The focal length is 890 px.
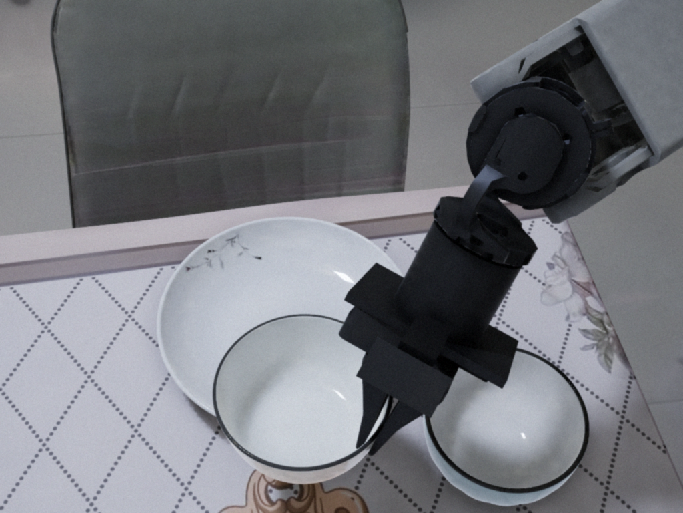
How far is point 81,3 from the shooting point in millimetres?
895

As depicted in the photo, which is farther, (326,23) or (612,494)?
(326,23)

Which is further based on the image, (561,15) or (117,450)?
(561,15)

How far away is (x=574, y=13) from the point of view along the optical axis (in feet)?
7.44

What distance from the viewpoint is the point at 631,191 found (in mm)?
1884

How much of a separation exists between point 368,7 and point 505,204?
0.941 feet

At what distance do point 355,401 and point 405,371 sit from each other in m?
0.19

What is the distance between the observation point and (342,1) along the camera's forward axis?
96.3cm

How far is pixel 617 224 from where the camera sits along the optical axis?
1823 mm

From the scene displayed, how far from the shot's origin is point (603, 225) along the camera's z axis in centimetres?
182.1

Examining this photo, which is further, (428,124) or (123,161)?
(428,124)

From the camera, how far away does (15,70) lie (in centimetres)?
205.4

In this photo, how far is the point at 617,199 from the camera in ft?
6.13

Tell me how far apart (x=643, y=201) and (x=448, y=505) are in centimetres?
136.9

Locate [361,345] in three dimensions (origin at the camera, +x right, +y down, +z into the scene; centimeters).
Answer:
(1.1, 5.2, 51.5)

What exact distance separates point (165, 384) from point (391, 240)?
0.792 feet

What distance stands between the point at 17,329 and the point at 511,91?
0.47 meters

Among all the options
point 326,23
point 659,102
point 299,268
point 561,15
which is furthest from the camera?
point 561,15

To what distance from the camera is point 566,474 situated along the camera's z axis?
603 mm

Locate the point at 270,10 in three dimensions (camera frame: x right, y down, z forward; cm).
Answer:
(-7.6, -26.4, 95.3)

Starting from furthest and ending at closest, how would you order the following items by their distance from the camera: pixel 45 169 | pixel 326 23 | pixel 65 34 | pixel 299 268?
pixel 45 169, pixel 326 23, pixel 65 34, pixel 299 268

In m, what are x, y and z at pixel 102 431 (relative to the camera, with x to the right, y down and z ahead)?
(-0.183, 0.134, 0.679)

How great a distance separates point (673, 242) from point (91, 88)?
127.5 cm
